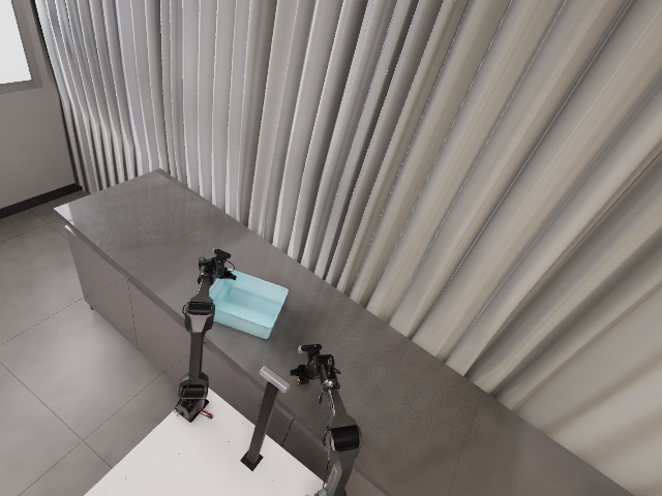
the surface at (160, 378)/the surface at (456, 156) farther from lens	the surface at (160, 378)
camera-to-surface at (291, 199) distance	1.91m
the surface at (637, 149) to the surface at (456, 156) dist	0.49m
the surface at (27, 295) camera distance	2.43m
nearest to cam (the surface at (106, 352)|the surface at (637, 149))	the surface at (637, 149)
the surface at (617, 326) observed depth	1.31m
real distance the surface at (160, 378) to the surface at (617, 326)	2.28m
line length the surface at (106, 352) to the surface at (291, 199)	1.51m
